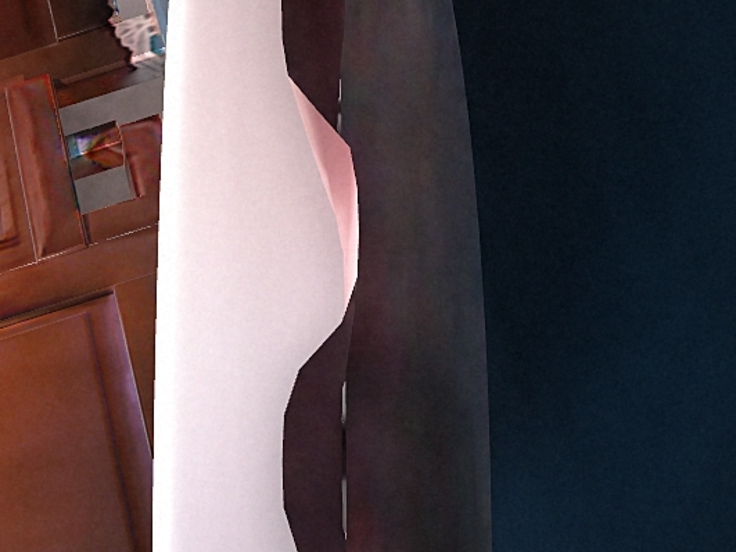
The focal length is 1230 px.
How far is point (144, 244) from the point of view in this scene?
813 millimetres

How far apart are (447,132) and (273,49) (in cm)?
2.4

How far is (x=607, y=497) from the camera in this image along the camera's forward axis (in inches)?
11.83

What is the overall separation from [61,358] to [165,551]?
0.648 meters

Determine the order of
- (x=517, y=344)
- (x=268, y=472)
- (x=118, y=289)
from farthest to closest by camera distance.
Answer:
(x=118, y=289), (x=517, y=344), (x=268, y=472)

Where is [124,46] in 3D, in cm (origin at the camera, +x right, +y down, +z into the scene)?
(-18.6, -17.5, 93.1)

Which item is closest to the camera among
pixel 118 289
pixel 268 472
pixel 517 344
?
pixel 268 472

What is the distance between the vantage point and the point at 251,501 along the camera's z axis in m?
0.128

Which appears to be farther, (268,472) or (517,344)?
(517,344)

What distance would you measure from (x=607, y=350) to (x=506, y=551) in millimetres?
112

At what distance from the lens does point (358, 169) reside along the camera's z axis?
133mm

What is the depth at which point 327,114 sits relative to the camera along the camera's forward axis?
0.127 m

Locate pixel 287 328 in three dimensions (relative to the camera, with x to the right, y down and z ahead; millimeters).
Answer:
(-9, 6, 130)

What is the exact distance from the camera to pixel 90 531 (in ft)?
2.287

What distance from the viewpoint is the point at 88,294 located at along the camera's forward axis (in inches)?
31.31

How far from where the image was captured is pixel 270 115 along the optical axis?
139 mm

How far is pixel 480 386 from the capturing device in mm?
159

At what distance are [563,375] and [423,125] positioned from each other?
180 mm

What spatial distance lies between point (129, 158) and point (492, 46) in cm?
58.1

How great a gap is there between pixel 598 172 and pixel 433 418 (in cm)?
15.6

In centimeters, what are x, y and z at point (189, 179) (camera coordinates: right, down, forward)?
(-2.2, -1.2, 15.1)
